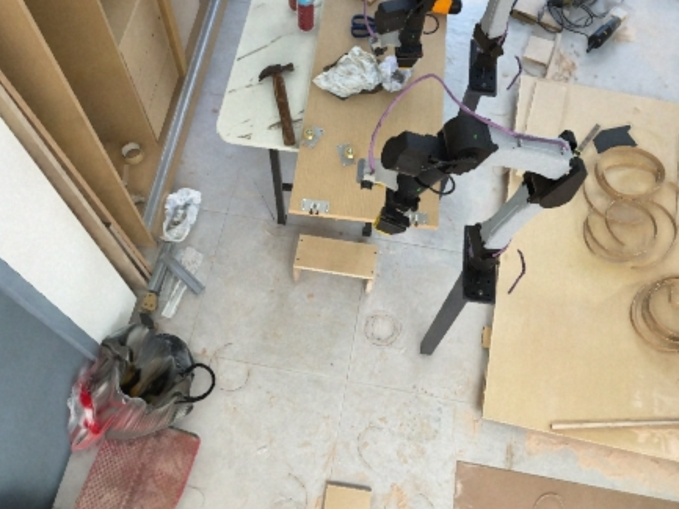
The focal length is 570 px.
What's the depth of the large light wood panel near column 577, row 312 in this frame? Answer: about 2.18 m
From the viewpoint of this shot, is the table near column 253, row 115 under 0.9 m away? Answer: no
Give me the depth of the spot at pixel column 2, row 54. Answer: about 1.37 m
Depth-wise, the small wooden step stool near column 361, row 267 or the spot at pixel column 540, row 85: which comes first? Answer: the small wooden step stool near column 361, row 267
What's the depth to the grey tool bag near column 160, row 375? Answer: about 1.96 m
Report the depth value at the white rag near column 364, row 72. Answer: about 1.69 m
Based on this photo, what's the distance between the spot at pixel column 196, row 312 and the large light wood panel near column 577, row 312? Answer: about 1.44 m
